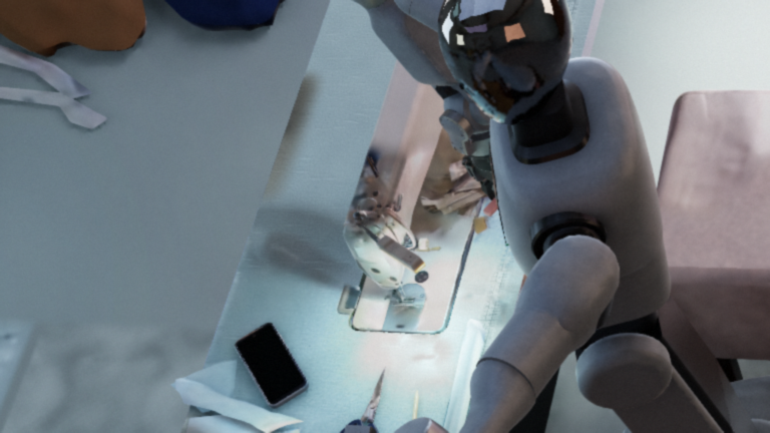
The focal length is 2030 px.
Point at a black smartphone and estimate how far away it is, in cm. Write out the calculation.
Position in the image: (260, 358)
Edges: (251, 377), (291, 353)
Span in pixels = √((291 - 251)² + (377 - 353)²) = 47 px
Actual span ≈ 7.9 cm
Distance from the camera = focal length · actual span / span in pixels = 2030 · 7.9 / 47 = 341.2 cm
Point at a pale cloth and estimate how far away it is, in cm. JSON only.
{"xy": [199, 393], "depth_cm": 347.1}
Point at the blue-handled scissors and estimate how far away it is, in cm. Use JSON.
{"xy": [369, 416], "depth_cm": 334.9}
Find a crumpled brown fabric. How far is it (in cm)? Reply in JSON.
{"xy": [461, 204], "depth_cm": 355.2}
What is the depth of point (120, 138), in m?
4.983
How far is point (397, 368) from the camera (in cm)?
340.2
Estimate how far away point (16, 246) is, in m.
4.868
